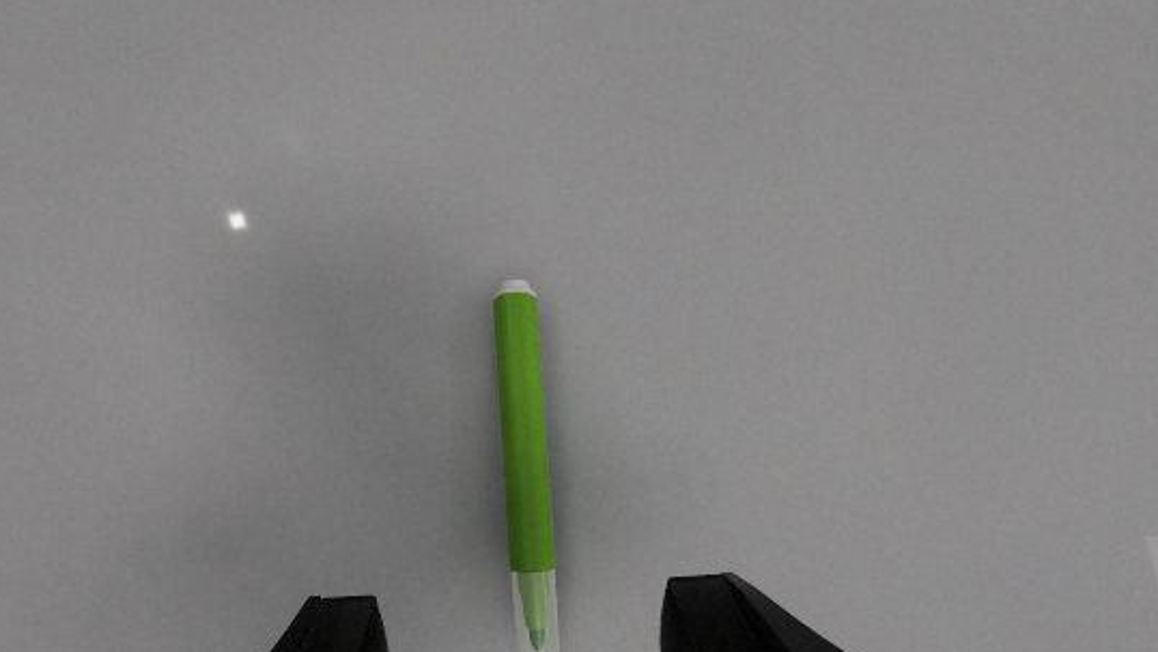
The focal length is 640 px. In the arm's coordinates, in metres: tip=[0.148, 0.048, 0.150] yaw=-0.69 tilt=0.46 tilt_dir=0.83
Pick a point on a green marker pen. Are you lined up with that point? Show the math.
Green marker pen: at (537, 534)
Spot straight below the gripper: (517, 583)
Gap right in the image ~ 0.006 m
Gap up in the image ~ 0.014 m
Image right, in the arm's axes = (cos(yaw), sin(yaw)) = (cos(-0.69), sin(-0.69)) = (0.771, -0.637)
Image up, in the arm's axes = (-sin(yaw), cos(yaw)) = (0.637, 0.771)
Move = gap right * image right + gap up * image up = 0.006 * (0.771, -0.637) + 0.014 * (0.637, 0.771) = (0.014, 0.007) m
New position = tip + move = (0.148, 0.048) + (0.014, 0.007) = (0.162, 0.055) m
Length of the move = sqrt(0.014**2 + 0.007**2) = 0.016 m
Lined up (within 0.02 m)? 0.016 < 0.02, so yes
